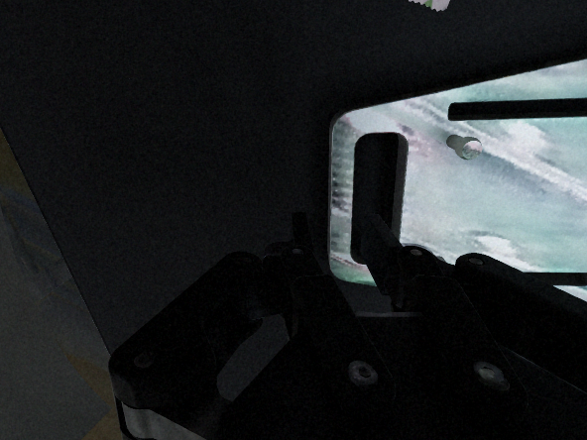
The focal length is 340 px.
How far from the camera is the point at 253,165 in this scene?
23.4 cm

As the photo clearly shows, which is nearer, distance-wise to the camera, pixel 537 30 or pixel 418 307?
pixel 418 307

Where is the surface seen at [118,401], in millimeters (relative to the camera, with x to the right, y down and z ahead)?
(-41, 42, 80)

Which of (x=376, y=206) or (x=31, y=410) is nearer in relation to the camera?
(x=376, y=206)

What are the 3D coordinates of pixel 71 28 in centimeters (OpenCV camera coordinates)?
(-14.0, -12.2, 19.9)

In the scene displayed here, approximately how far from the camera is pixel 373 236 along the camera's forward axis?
155 millimetres

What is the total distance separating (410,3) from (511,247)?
16.0cm

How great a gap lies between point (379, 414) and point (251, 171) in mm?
187

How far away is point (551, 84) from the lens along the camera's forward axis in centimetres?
19.0

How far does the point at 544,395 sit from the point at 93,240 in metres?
0.279

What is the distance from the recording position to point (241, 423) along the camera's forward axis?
68 millimetres

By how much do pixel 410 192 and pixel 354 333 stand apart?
153mm

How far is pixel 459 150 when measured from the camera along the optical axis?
18.4cm

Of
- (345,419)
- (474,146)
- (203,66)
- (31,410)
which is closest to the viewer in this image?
(345,419)

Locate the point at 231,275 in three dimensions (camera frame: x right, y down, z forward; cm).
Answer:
(-2.0, 1.7, 11.0)

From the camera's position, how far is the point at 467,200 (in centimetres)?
21.8

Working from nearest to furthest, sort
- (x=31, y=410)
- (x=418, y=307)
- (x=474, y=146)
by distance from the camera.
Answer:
(x=418, y=307), (x=474, y=146), (x=31, y=410)

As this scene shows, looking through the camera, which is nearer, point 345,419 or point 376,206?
point 345,419

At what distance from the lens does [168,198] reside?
0.805 feet

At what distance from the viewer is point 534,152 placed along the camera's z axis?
8.07 inches

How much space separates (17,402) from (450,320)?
2.112 ft

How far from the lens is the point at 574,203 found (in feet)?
0.713

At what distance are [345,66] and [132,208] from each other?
180mm
